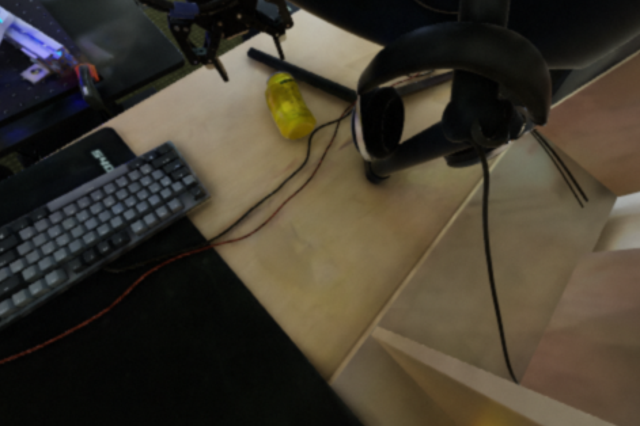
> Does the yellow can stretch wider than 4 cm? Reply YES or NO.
YES.
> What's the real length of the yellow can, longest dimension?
I'd put the yellow can at 12.9 cm.
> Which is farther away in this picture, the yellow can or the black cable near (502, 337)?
The yellow can is farther.
